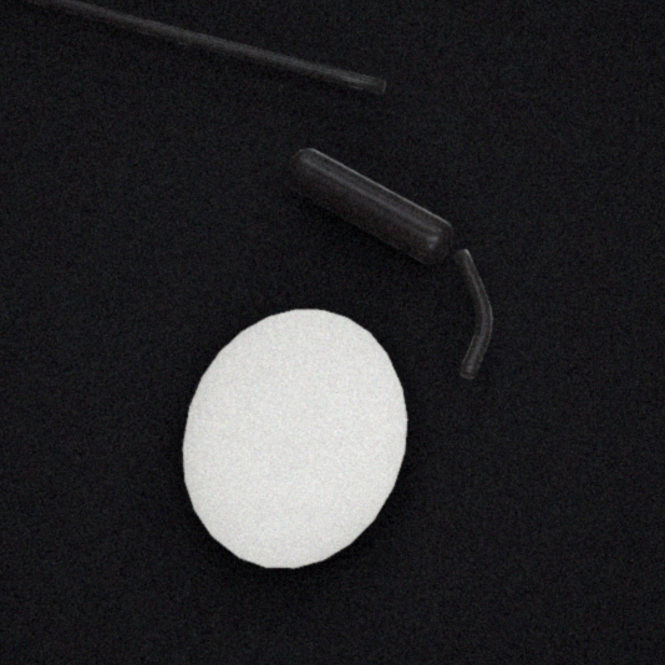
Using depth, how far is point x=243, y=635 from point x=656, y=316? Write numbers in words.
One hundred thirteen millimetres.
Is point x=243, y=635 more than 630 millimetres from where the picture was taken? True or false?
False.
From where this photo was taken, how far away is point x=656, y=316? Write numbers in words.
Three hundred eight millimetres.
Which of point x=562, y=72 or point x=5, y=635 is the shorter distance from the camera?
Point x=5, y=635.
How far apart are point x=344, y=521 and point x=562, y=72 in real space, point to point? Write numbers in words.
One hundred thirty-nine millimetres.
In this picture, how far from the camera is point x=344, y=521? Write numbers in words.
Two hundred sixty-three millimetres.
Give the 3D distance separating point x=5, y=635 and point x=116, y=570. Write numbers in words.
Twenty-five millimetres.
